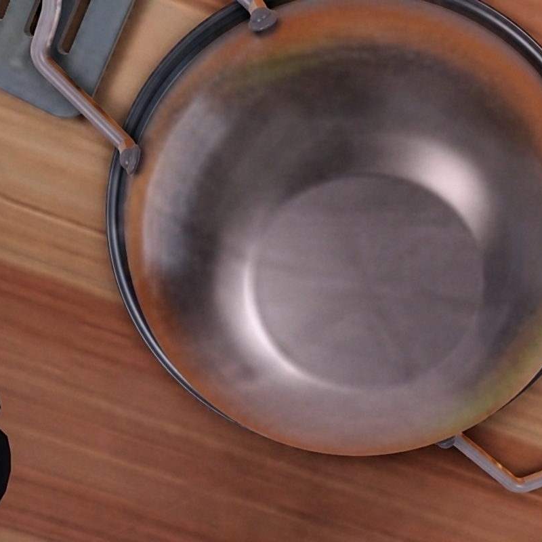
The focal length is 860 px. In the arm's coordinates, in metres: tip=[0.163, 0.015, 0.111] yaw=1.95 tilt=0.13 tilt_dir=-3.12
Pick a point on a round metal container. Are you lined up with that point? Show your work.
Round metal container: pixel (366, 177)
Spot straight below the gripper: (309, 330)
Gap right in the picture ≈ 0.009 m
Gap up in the picture ≈ 0.025 m
Picture right, in the arm's axes = (cos(yaw), sin(yaw)) = (cos(1.95), sin(1.95)) = (-0.370, 0.929)
Picture up, in the arm's axes = (-sin(yaw), cos(yaw)) = (-0.929, -0.370)
Move = gap right × picture right + gap up × picture up = 0.009 × (-0.370, 0.929) + 0.025 × (-0.929, -0.370) = (-0.027, -0.001) m
New position = tip + move = (0.163, 0.015) + (-0.027, -0.001) = (0.136, 0.014) m
Length of the move = √((-0.027)² + (-0.001)²) = 0.027 m
Lined up (within 0.02 m)? 0.027 ≥ 0.02, so no
